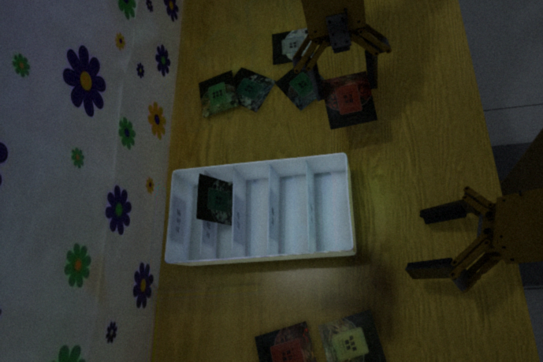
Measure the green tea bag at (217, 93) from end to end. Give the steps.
Actual size ≈ 7.8 cm
Edge pixels: (200, 100), (234, 87)
Size in the image = √((234 - 200)² + (100 - 87)²) = 36 px
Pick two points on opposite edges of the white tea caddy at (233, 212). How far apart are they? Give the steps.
Actual size ≈ 31.9 cm
Edge pixels: (167, 218), (352, 203)
Size in the image = √((352 - 167)² + (218 - 203)²) = 186 px
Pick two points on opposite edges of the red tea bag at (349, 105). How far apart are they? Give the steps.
Actual size ≈ 8.7 cm
Edge pixels: (343, 75), (354, 125)
Size in the image = √((354 - 343)² + (125 - 75)²) = 51 px
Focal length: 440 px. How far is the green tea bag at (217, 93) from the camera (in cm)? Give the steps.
Distance from the camera = focal length · actual size / size in the image = 440 · 7.8 / 36 = 95.3 cm
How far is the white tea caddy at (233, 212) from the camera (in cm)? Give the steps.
Distance from the camera = focal length · actual size / size in the image = 440 · 31.9 / 186 = 75.5 cm
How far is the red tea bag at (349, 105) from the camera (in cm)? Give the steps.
Distance from the camera = focal length · actual size / size in the image = 440 · 8.7 / 51 = 75.1 cm
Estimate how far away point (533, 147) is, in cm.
102.0
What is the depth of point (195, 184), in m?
0.83
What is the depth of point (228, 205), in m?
0.79
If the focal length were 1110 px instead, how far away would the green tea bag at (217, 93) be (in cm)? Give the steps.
Distance from the camera = focal length · actual size / size in the image = 1110 · 7.8 / 36 = 240.5 cm
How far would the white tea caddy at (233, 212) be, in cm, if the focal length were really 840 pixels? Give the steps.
Distance from the camera = focal length · actual size / size in the image = 840 · 31.9 / 186 = 144.1 cm
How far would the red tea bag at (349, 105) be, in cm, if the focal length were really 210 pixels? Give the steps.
Distance from the camera = focal length · actual size / size in the image = 210 · 8.7 / 51 = 35.8 cm
